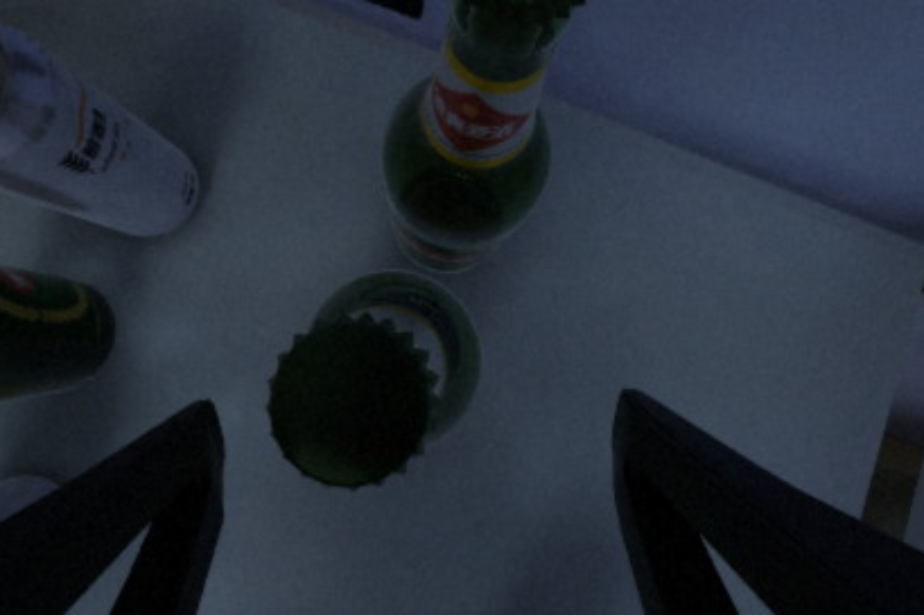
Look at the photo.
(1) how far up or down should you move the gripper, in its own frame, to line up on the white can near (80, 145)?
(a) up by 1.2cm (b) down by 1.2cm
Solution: (a) up by 1.2cm
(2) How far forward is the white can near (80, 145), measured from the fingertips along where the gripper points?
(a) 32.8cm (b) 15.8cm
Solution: (b) 15.8cm
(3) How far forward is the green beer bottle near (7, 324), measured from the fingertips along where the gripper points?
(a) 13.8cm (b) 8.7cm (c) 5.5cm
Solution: (a) 13.8cm
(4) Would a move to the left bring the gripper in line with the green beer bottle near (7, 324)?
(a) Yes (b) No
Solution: (a) Yes
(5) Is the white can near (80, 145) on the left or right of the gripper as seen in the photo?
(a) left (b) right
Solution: (a) left
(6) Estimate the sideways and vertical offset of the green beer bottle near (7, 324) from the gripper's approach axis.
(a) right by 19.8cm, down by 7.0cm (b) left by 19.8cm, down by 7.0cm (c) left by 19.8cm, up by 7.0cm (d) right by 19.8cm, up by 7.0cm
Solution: (b) left by 19.8cm, down by 7.0cm
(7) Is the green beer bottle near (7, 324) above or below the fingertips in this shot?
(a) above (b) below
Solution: (a) above
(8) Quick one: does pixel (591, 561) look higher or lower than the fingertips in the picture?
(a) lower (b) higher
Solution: (a) lower
